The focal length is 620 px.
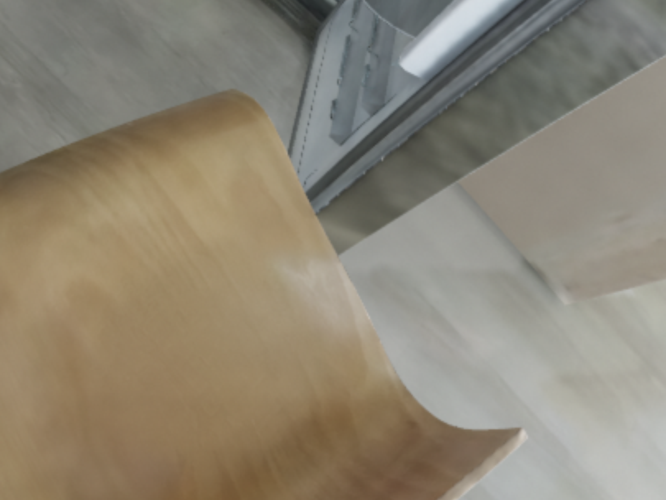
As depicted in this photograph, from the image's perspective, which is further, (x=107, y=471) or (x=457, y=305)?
(x=457, y=305)

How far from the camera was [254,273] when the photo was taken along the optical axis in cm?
50.4

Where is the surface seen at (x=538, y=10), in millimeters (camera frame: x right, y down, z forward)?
(168, -203, 471)

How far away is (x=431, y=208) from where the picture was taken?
1363 millimetres

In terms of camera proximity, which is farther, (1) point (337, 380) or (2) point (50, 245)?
(1) point (337, 380)

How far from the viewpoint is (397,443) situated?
19.29 inches

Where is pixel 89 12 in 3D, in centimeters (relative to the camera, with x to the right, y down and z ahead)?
(-49.4, -49.4, 113.6)

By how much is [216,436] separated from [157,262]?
14.4cm

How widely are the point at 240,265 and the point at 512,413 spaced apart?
1.002m

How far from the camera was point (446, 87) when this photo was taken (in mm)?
592

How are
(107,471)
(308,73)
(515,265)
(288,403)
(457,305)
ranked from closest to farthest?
(107,471) < (288,403) < (308,73) < (457,305) < (515,265)

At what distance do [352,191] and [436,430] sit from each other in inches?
15.95

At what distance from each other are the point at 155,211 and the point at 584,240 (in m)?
1.066

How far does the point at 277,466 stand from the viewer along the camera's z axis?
1.530 ft

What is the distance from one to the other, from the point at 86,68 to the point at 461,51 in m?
0.812

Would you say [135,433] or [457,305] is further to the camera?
[457,305]

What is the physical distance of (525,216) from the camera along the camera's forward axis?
4.438 ft

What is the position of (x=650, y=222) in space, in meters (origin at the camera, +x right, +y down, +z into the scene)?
(0.638, -0.067, 1.132)

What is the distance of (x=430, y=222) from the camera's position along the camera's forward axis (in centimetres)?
134.9

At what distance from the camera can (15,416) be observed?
1.282 ft

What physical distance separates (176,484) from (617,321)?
56.47 inches

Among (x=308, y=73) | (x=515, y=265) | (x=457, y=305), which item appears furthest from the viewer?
(x=515, y=265)

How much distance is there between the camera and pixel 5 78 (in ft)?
3.367
